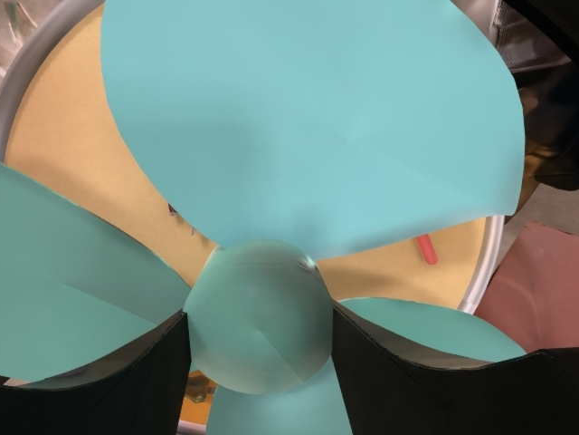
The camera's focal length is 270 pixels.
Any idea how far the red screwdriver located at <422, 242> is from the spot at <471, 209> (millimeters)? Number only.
56

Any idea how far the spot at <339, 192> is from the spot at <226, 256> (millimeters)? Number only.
67

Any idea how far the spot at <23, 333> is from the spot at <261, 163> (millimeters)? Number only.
167

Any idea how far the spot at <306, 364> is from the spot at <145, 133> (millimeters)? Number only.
128

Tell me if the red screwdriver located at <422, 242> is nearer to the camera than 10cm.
no

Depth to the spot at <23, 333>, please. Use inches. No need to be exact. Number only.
6

